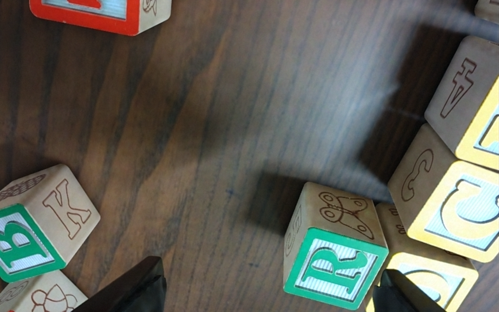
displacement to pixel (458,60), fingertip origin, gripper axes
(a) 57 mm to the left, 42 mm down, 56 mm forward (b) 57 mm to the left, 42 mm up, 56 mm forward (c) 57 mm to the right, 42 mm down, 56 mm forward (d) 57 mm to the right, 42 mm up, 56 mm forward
d
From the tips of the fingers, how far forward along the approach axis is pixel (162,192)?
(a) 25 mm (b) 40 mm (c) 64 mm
c
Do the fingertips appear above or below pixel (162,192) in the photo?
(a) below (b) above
a
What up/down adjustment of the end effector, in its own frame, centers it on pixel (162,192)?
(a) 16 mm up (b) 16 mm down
b
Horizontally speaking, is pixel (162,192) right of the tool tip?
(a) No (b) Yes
a
